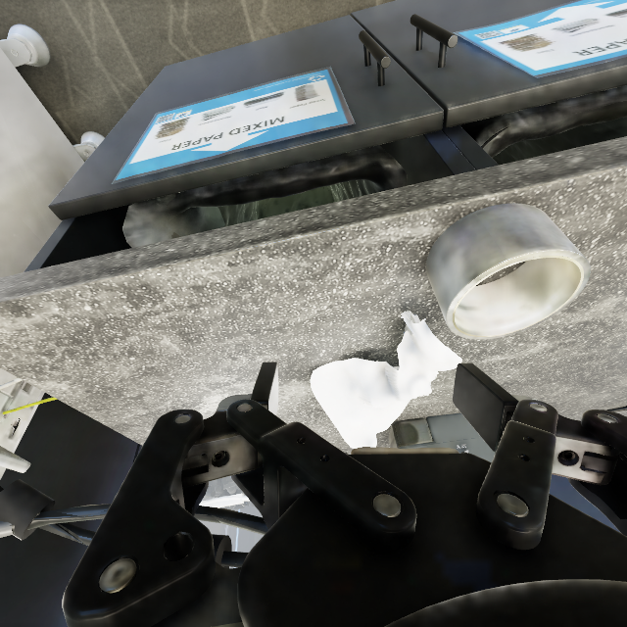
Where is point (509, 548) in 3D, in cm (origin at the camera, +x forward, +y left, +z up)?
(6.5, -3.9, -4.7)

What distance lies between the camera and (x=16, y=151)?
0.73 m

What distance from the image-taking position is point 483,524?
67mm

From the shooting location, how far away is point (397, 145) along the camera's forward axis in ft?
1.57

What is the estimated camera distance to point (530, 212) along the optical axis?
20.9 cm

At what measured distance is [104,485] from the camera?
0.80m

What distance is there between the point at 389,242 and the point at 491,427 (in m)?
0.14

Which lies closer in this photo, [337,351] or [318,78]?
[337,351]

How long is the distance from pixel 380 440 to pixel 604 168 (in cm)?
46.1

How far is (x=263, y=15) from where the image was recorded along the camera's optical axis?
2.539 ft

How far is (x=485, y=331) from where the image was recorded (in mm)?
245

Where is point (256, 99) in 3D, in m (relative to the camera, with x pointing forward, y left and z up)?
(0.469, 0.082, 0.308)

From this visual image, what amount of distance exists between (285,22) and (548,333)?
0.91 meters

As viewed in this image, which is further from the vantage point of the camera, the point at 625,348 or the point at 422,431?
the point at 422,431

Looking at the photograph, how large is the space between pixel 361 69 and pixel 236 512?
56.8cm

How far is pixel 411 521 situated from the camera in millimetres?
63

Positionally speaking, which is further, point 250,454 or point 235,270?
point 235,270
